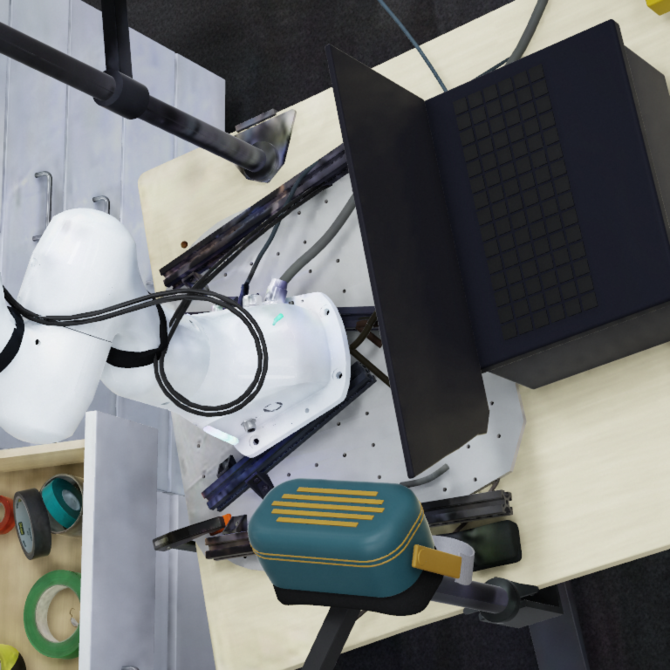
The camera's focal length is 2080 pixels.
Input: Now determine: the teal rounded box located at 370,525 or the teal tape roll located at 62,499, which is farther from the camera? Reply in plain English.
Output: The teal tape roll is the more distant one.
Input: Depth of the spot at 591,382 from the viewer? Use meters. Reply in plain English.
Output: Approximately 2.30 m.
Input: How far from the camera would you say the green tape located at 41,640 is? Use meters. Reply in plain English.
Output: 2.81 m, roughly.
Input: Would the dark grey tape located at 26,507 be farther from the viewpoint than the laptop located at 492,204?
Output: Yes
